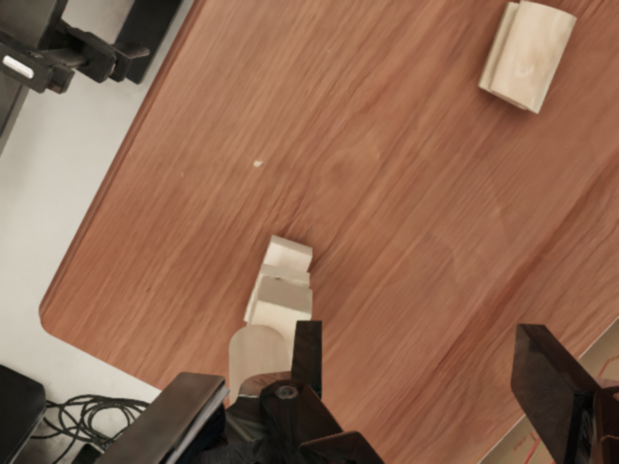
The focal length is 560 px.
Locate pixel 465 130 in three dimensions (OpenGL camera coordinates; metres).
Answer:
(0.095, 0.062, -0.340)

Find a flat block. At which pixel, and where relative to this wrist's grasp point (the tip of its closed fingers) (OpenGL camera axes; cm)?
(295, 276), offset (-3.9, 0.9, -15.1)

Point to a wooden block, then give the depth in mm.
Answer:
(524,78), 298 mm

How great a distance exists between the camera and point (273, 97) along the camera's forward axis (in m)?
0.335

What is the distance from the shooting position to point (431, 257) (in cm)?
37.1

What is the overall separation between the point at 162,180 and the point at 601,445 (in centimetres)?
30.4

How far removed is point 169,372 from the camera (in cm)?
40.8

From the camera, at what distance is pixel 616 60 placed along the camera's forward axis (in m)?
0.324

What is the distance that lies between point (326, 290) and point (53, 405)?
1.193m

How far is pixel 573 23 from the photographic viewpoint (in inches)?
11.56

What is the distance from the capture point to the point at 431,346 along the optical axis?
0.396 metres

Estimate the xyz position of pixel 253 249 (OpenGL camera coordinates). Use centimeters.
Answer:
(-3.7, -1.2, -37.2)

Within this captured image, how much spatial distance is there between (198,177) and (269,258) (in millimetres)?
68

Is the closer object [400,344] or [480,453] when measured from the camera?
[400,344]

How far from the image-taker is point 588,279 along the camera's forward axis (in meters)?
0.375

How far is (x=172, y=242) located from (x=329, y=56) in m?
0.155

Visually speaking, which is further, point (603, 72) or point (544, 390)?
point (603, 72)

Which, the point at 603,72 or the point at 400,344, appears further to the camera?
the point at 400,344

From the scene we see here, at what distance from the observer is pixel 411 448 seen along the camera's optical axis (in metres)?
0.429
